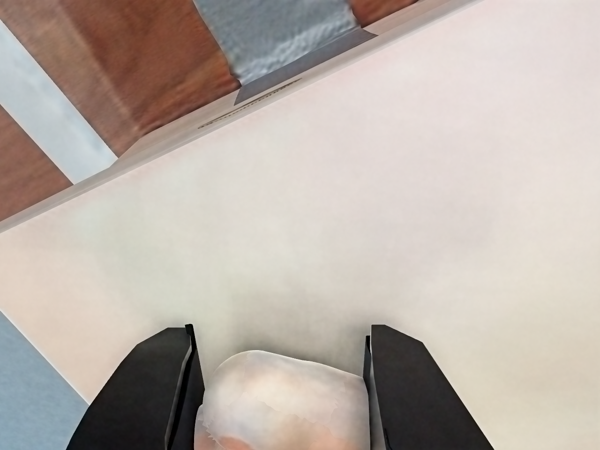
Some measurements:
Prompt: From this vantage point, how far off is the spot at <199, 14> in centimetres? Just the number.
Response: 17.5

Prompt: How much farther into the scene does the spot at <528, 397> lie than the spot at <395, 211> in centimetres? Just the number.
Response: 2.4

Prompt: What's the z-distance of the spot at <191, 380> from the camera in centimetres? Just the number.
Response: 8.8

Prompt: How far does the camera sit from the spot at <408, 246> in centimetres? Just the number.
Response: 10.1

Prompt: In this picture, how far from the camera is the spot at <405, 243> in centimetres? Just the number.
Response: 10.0

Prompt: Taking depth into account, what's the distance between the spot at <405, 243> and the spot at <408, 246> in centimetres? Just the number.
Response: 0.1

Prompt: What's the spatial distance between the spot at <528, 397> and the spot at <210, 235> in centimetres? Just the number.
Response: 9.0

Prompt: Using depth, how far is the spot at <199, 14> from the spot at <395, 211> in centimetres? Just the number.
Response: 12.2

